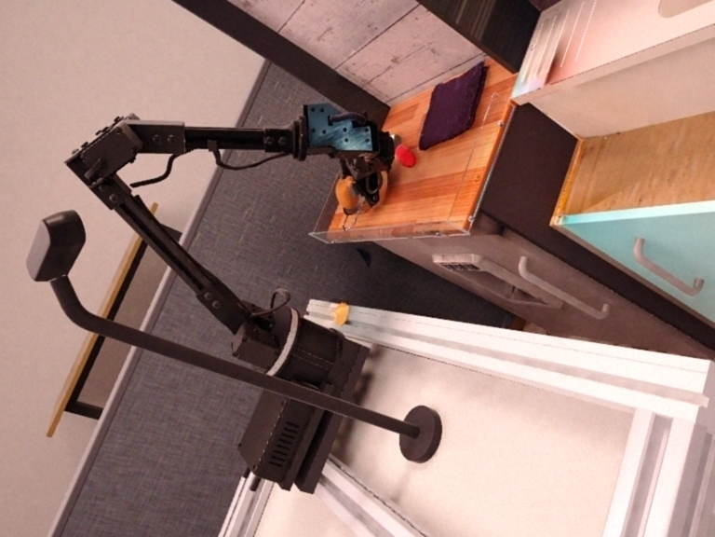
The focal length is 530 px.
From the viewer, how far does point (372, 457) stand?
0.649m

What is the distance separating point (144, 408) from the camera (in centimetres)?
89.7

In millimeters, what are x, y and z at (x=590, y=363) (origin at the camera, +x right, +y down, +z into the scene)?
(172, 70, 395)

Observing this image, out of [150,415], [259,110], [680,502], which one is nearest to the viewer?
[680,502]

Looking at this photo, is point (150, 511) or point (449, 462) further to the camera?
point (150, 511)

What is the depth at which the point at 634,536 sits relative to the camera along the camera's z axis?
0.332 metres

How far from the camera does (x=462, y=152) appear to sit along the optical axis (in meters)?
0.670

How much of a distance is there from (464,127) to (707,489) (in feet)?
1.545

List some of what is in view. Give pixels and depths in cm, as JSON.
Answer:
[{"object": "spoon", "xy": [408, 160], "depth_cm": 76.9}, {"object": "dark purple cloth", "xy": [446, 100], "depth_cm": 74.0}]

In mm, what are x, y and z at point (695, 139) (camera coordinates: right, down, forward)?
(338, -129, 534)

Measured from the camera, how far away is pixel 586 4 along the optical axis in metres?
0.574

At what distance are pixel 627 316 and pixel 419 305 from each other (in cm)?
43.7

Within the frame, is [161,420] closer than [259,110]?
Yes

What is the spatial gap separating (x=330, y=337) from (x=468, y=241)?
0.740 ft

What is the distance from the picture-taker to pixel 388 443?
634 mm

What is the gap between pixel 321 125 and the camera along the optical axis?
568 millimetres

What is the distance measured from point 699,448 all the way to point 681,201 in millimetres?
286

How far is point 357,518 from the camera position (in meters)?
0.561
